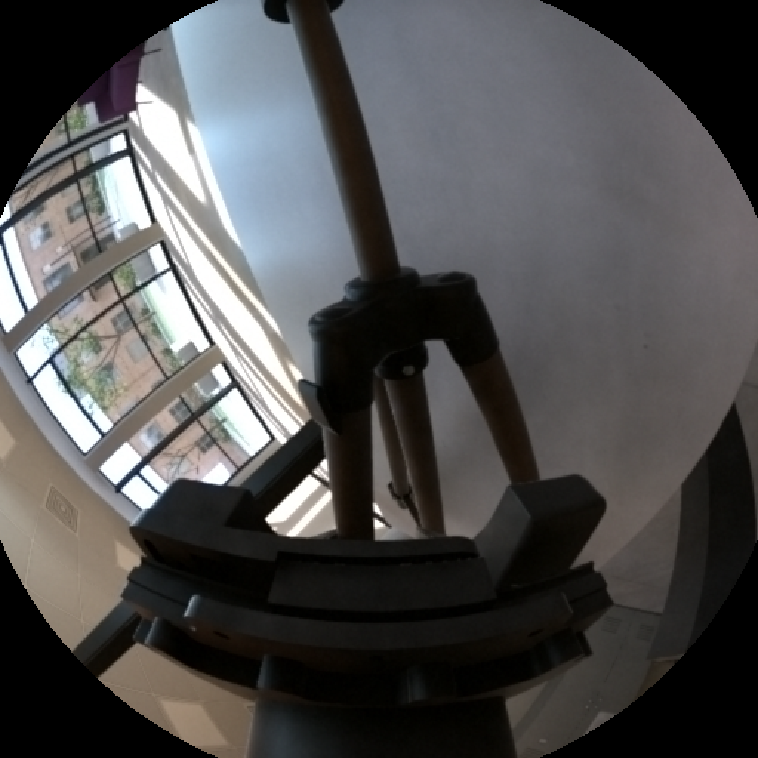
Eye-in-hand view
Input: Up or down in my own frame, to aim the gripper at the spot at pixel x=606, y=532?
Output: The gripper should go down.
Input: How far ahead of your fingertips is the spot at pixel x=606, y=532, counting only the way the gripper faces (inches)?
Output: The spot at pixel x=606, y=532: 0.4 in.
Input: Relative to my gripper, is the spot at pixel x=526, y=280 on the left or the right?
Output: Looks like right.
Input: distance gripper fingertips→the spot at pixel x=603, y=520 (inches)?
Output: 7.9 in in a straight line.
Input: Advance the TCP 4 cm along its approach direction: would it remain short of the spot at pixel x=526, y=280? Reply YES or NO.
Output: NO
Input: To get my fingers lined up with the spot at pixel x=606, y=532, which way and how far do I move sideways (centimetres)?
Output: Estimate: 21.0 cm to the right.
